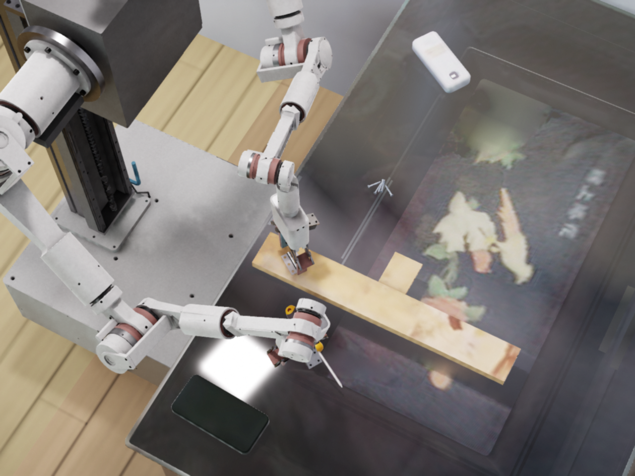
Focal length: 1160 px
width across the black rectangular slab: 9 cm.
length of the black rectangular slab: 18 cm.
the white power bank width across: 7 cm.
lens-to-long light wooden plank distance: 229 cm.
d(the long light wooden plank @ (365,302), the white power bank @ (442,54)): 63 cm.
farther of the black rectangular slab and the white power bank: The white power bank.
